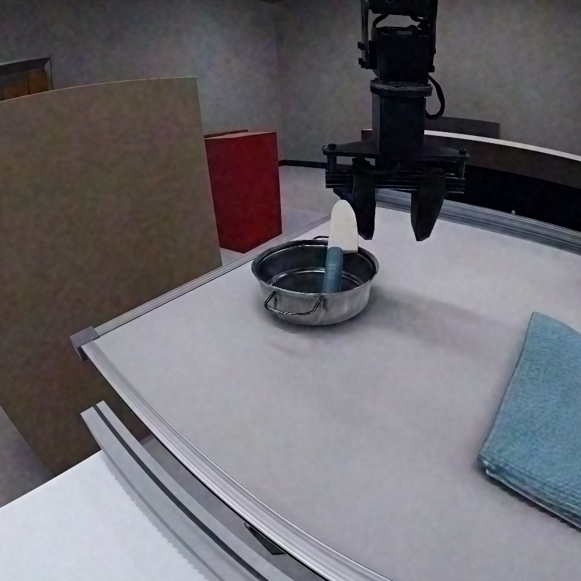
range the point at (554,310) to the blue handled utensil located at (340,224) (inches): 8
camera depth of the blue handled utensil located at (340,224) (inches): 12
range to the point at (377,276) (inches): 12
